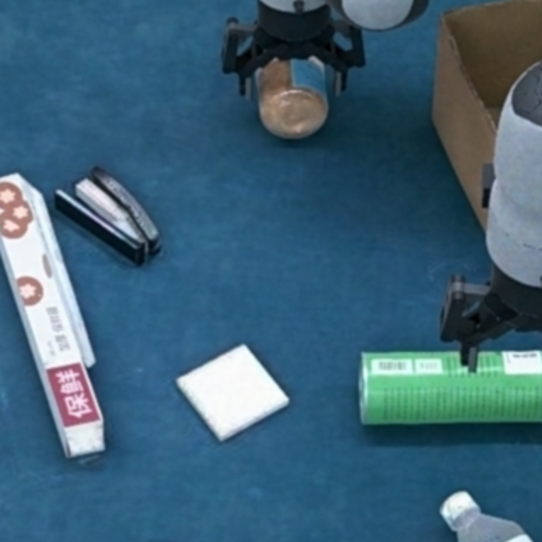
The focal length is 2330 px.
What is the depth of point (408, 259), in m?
2.347
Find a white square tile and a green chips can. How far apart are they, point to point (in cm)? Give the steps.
White square tile: pixel (231, 398), depth: about 223.2 cm
Green chips can: pixel (421, 391), depth: about 217.0 cm
Difference in the image plane: about 17.5 cm
Depth difference = 223.2 - 217.0 = 6.2 cm
Total distance = sqrt(difference in the image plane^2 + depth difference^2) = sqrt(17.5^2 + 6.2^2) = 18.6 cm
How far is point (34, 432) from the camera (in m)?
2.222
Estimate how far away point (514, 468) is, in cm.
218.3
